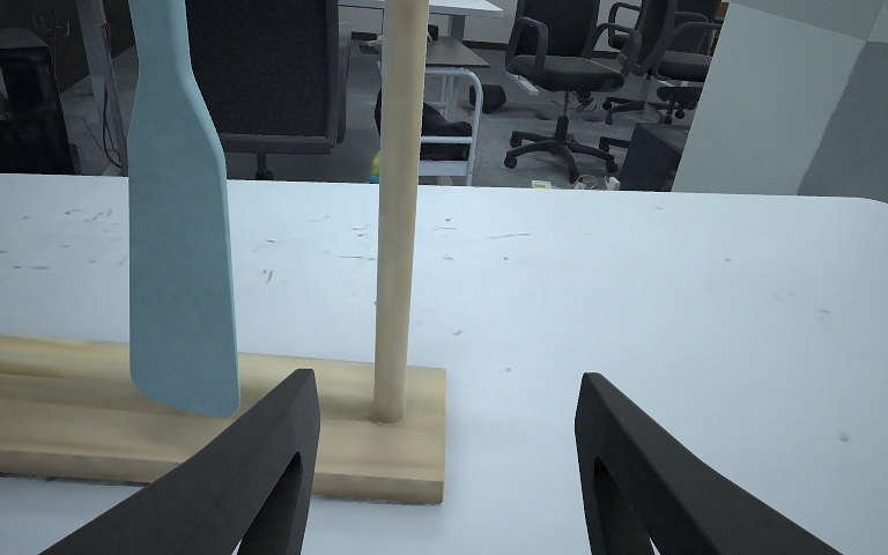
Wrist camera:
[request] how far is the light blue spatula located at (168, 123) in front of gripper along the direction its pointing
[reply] 11.9 cm in the pointing direction.
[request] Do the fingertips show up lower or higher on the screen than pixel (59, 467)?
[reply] In the photo, the fingertips appear higher than pixel (59, 467).
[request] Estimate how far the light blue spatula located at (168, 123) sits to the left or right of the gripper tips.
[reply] Looks like 9.7 cm left.
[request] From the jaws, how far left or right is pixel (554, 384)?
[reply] It comes to 6.4 cm right.
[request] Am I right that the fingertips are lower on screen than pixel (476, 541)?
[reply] No.
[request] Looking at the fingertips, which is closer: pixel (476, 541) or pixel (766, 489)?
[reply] Pixel (476, 541).
